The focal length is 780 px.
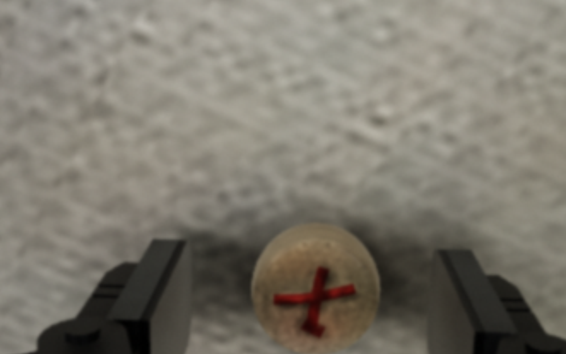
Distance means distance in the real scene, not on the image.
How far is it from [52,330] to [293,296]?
0.053 meters

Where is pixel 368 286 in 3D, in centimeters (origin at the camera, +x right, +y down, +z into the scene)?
(1.6, 2.1, 15.1)

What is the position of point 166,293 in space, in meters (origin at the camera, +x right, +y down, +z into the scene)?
(-0.019, 0.019, 0.131)

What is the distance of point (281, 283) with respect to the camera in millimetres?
151

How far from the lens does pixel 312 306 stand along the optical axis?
153 millimetres

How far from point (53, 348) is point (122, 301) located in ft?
0.058

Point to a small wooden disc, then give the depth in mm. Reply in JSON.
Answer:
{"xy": [315, 295], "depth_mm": 152}

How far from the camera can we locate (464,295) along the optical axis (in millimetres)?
129

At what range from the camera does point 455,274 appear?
0.137 meters

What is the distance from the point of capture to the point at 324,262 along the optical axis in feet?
0.492

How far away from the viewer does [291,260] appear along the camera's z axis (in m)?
0.150

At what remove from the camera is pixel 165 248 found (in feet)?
0.478

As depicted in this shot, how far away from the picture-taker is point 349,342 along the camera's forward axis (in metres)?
0.155
